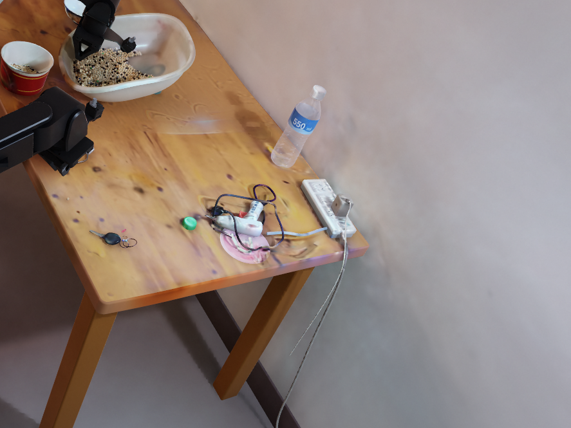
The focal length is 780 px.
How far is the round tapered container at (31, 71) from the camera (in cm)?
187.8
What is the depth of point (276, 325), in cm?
204.8
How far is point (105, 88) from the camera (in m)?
1.751
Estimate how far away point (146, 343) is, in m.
2.290
